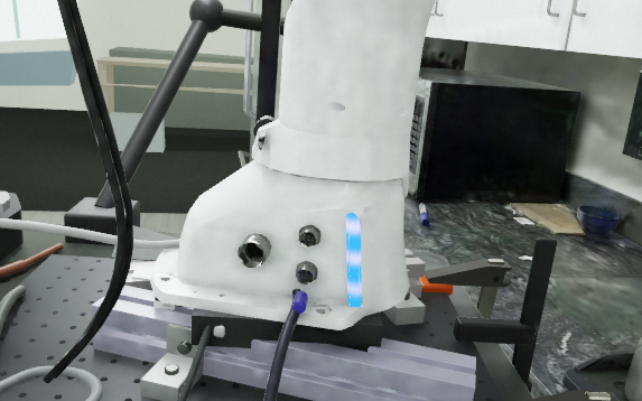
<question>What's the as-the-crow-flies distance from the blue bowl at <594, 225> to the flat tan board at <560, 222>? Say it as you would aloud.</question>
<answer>Ten centimetres.</answer>
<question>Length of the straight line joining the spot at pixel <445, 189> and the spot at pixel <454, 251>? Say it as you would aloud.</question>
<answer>Forty-one centimetres.</answer>
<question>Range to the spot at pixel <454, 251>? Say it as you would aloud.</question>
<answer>One hundred thirty-six centimetres.</answer>
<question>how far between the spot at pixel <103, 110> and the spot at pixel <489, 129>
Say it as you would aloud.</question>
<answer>One hundred forty-nine centimetres.</answer>
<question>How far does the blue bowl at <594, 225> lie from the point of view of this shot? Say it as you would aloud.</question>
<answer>One hundred fifty-four centimetres.</answer>
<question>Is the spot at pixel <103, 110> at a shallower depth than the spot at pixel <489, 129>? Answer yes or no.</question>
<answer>Yes.</answer>
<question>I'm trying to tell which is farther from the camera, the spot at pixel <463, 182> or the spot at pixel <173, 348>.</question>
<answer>The spot at pixel <463, 182>.</answer>
